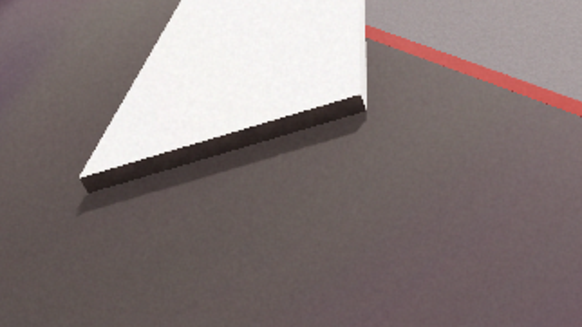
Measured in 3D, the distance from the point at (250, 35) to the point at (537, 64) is 174.8 cm.
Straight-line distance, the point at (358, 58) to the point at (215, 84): 1.9 cm.
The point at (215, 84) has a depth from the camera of 17.2 cm.
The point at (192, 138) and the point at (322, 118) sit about 1.6 cm from each other.
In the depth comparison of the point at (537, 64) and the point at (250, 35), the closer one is the point at (250, 35).
